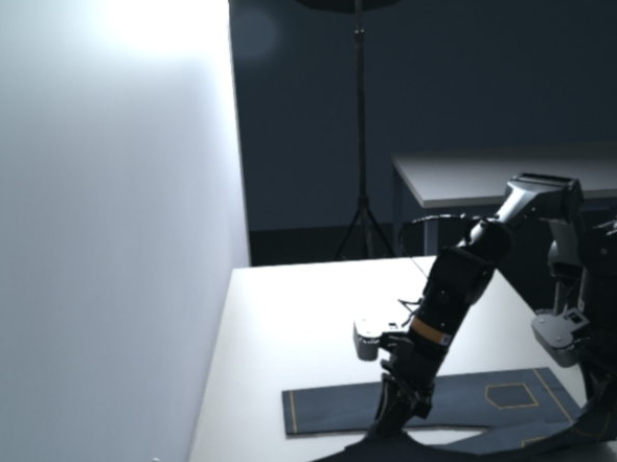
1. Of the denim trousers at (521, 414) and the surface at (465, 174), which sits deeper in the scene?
surface at (465, 174)
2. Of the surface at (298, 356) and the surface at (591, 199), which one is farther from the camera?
surface at (591, 199)
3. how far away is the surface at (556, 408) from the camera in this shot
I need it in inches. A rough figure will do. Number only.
37
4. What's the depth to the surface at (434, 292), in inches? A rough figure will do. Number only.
29
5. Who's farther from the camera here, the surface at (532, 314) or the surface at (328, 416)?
surface at (532, 314)
